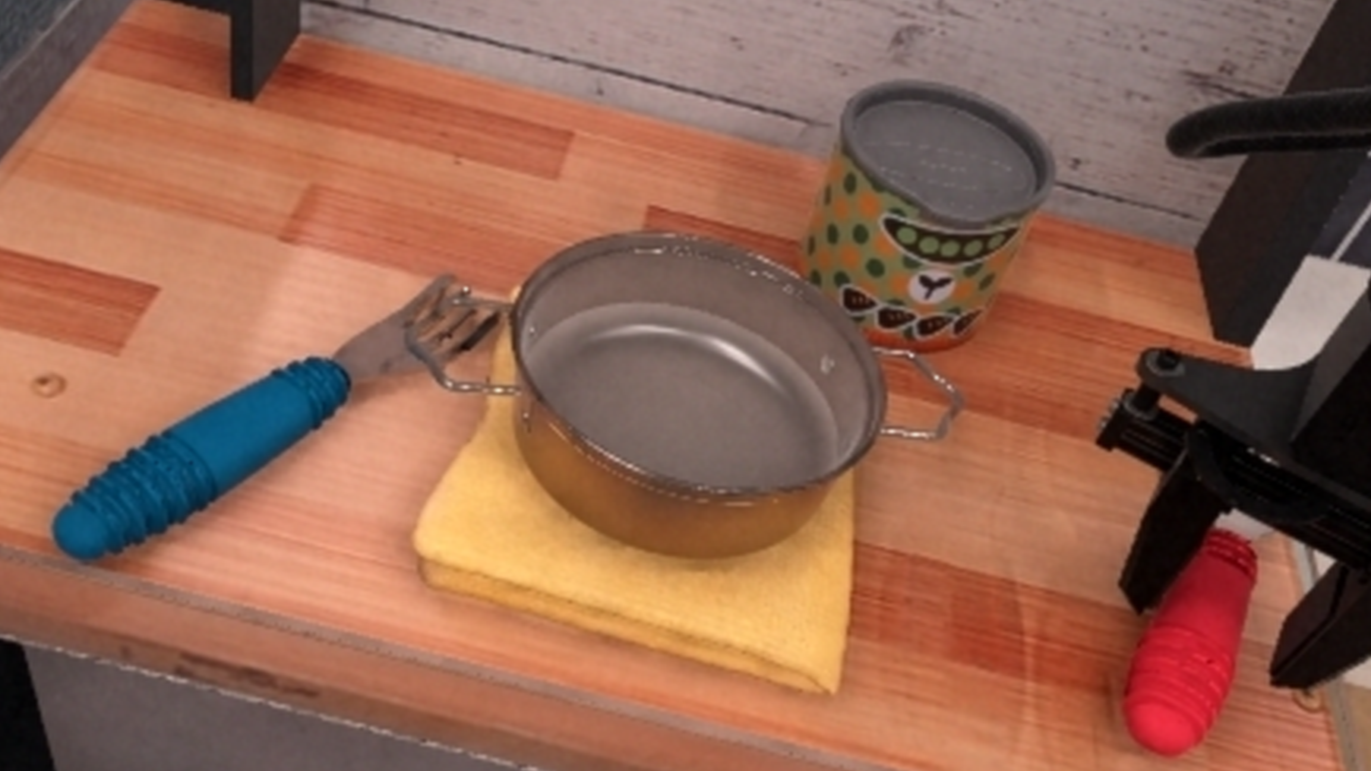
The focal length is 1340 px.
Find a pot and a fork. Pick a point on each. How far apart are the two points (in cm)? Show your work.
Pot: at (680, 402), depth ≈ 38.5 cm
Fork: at (153, 500), depth ≈ 32.8 cm
Gap in the image plane ≈ 13.5 cm
Depth gap = 38.5 - 32.8 = 5.7 cm
Distance = sqrt(gap in the image plane^2 + depth gap^2) = sqrt(13.5^2 + 5.7^2) = 14.7 cm
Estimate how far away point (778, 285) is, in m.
0.388
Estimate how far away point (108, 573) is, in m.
0.326
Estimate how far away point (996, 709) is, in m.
0.345
